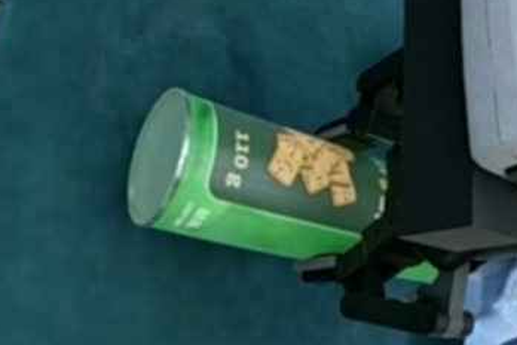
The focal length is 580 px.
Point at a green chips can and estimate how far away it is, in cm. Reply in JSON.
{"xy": [184, 191], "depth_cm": 23.6}
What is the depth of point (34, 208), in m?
0.263
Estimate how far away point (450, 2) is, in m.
0.158
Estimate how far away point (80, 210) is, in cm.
27.8
